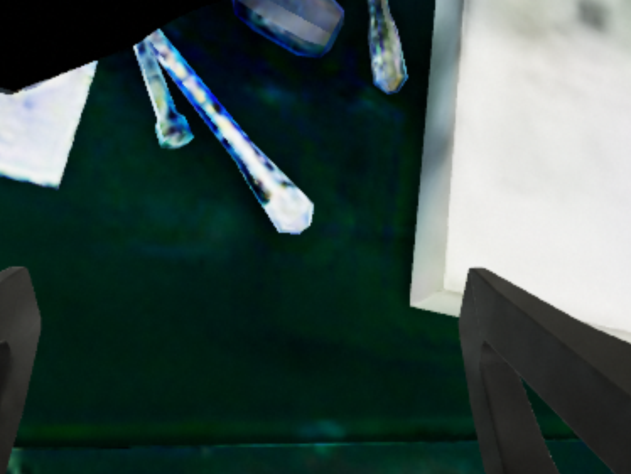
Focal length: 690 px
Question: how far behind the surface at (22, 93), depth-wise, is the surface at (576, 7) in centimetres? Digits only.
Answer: 6.8

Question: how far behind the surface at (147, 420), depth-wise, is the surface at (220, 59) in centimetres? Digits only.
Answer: 5.8

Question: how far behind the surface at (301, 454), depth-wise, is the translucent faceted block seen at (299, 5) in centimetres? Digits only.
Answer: 5.0

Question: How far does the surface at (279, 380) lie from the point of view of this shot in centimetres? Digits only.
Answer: 27.5

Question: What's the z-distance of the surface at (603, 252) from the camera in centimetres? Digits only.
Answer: 30.3

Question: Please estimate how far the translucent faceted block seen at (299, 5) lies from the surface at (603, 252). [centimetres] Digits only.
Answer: 16.9

